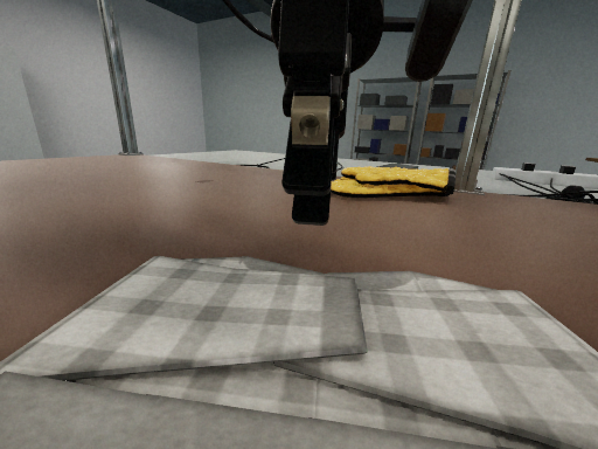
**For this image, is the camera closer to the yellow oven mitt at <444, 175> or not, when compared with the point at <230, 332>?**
No.

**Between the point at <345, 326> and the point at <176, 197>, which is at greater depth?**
The point at <176, 197>.

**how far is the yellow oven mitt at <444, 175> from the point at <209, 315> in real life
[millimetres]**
498 mm.

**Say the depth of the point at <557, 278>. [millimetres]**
229 mm.

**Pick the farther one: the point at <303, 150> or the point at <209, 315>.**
The point at <209, 315>.

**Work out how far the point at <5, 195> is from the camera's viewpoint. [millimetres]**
417 mm.

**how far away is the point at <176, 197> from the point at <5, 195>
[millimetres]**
256 mm.

